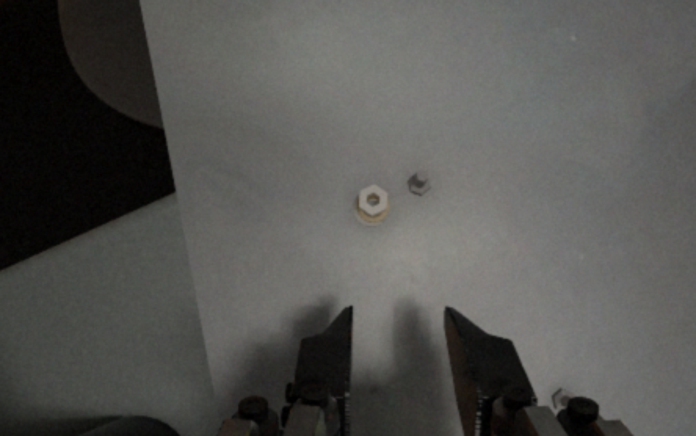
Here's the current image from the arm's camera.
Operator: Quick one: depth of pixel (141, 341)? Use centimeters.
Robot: Around 76.0 centimeters.
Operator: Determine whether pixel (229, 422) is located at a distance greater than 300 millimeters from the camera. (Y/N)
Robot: N.
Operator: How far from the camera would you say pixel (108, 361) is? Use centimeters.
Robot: Around 75.8 centimeters.
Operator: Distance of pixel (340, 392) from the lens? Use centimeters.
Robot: Around 14.7 centimeters.
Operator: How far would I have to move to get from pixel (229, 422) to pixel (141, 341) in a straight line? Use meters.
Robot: Around 0.680 meters.
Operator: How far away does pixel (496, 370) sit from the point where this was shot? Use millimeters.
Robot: Around 155 millimeters.
